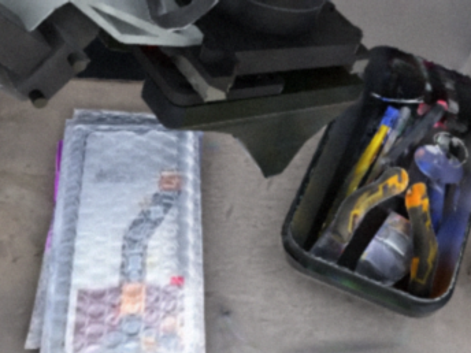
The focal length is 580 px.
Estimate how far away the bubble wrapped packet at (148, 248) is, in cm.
35.0
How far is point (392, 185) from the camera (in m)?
0.396
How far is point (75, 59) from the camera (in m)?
0.176
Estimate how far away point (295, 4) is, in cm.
21.4
